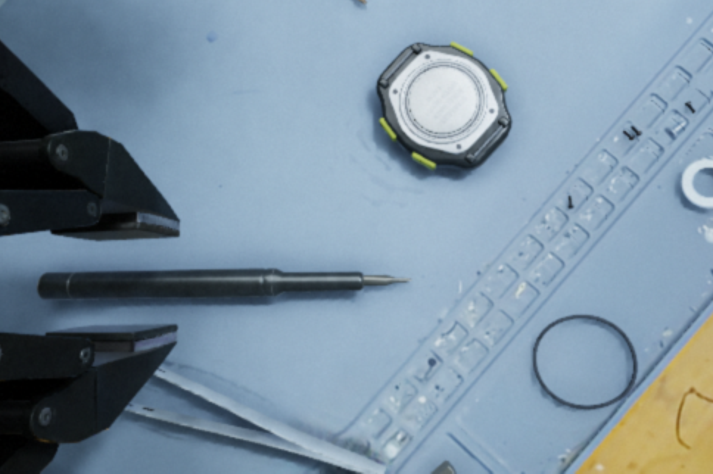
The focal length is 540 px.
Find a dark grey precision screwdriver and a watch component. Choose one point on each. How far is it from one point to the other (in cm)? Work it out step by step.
Dark grey precision screwdriver: at (46, 287), depth ≈ 19.3 cm
Watch component: at (467, 106), depth ≈ 18.5 cm
Difference across the image ≈ 16.4 cm
Depth difference = 19.3 - 18.5 = 0.8 cm
Straight-line distance = √(difference across the image² + depth difference²) = √(16.4² + 0.8²) = 16.4 cm
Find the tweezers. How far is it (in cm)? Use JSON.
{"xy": [343, 460], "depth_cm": 17.6}
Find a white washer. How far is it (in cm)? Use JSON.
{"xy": [701, 202], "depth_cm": 18.1}
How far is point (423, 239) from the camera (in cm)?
19.2
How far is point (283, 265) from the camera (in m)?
0.196
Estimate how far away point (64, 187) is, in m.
0.120
